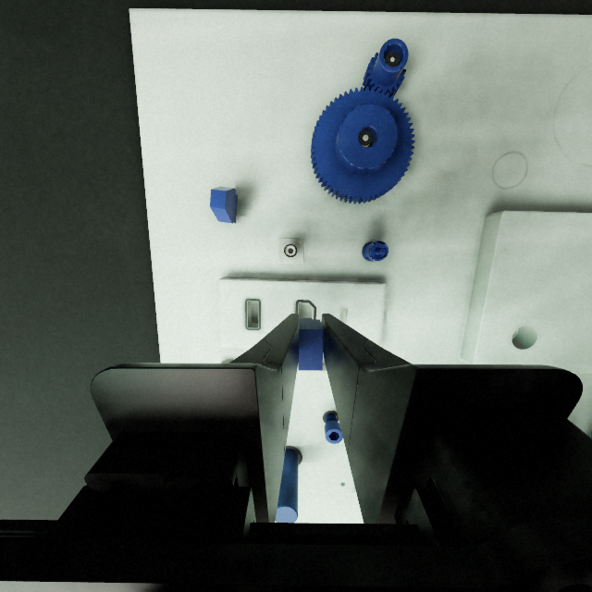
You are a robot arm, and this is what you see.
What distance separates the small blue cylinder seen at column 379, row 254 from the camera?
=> 142 millimetres
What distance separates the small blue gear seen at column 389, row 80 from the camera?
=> 123 millimetres
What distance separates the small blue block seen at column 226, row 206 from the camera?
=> 127 millimetres
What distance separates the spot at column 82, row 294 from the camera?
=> 171 millimetres
